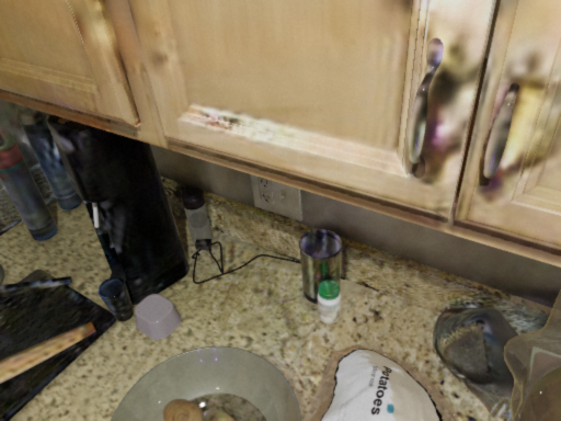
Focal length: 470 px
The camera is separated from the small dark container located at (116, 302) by 37.6 inches.
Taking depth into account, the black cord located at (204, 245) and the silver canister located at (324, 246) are 12.2 inches apart.
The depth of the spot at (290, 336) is 37.2 inches.
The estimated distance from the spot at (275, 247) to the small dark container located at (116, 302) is 14.6 inches.
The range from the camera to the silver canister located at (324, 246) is 39.3 inches.
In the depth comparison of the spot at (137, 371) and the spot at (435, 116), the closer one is the spot at (435, 116).
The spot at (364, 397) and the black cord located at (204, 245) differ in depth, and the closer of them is the spot at (364, 397).
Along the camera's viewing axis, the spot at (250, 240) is 45.5 inches out.
